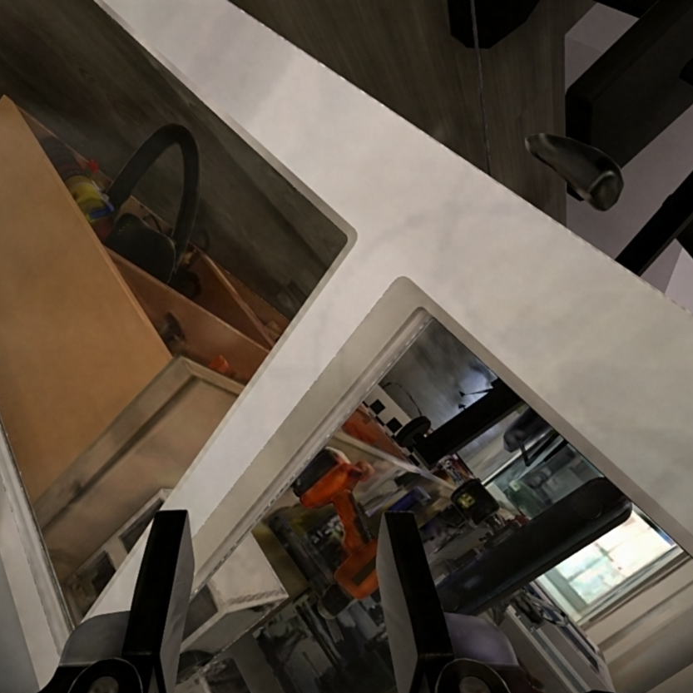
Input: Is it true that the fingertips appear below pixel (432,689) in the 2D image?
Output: No.
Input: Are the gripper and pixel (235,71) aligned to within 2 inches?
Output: No.
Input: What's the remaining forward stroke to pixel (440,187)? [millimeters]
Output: 167 millimeters.
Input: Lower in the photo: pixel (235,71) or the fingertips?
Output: The fingertips.
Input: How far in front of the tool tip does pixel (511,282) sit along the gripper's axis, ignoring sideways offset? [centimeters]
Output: 12.0 centimeters.
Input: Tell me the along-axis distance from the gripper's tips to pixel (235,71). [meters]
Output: 0.315 meters.
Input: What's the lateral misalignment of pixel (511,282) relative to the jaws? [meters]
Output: 0.098 meters to the right.
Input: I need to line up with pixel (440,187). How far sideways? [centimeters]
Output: 7.5 centimeters to the right.
